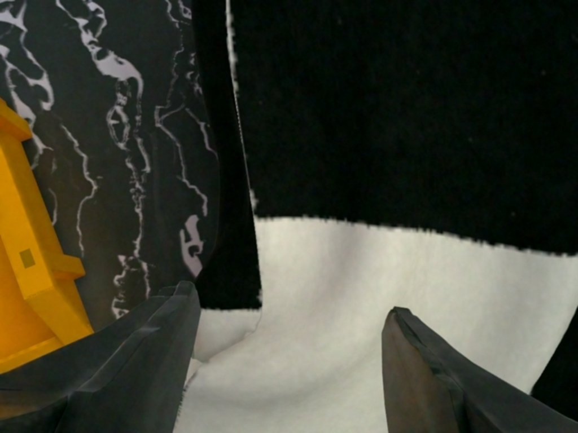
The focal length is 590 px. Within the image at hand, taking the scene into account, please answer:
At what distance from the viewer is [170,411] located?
4.96 inches

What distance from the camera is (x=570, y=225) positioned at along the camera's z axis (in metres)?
0.202

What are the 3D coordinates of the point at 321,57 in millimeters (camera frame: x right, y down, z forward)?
(12, -58, 214)

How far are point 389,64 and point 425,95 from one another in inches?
0.66

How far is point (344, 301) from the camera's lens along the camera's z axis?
20.7 cm

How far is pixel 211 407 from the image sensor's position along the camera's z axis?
238mm

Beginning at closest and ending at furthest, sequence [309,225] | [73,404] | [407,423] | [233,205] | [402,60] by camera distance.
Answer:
[73,404]
[407,423]
[402,60]
[309,225]
[233,205]

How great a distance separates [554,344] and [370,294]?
70 mm

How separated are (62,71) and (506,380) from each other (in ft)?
0.986

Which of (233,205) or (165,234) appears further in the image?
(165,234)

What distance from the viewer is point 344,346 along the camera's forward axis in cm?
20.7

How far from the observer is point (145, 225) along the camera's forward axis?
348 mm

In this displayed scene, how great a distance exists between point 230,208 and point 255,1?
0.271 ft

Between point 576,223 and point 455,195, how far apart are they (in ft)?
0.135

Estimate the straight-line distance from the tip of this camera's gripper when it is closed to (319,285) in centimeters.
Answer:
8.3

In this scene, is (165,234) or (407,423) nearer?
(407,423)

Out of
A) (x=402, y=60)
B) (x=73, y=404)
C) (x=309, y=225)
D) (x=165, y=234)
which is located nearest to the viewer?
(x=73, y=404)

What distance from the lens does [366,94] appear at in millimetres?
202

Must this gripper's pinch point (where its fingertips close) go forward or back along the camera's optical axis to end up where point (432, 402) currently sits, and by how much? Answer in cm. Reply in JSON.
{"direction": "back", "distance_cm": 3.8}

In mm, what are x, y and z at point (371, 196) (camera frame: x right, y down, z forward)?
(28, -7, 202)

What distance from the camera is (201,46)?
0.815 feet

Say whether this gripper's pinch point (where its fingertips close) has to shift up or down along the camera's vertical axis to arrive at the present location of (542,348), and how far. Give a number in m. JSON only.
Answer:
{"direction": "down", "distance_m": 0.029}

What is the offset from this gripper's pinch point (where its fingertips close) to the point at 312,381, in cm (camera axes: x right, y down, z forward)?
(0.8, 4.2, 7.5)

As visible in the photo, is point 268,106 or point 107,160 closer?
point 268,106

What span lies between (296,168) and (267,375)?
0.253 ft

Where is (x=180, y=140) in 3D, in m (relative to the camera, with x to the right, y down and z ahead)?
(-0.066, -0.046, 0.356)

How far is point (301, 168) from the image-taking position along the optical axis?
0.723ft
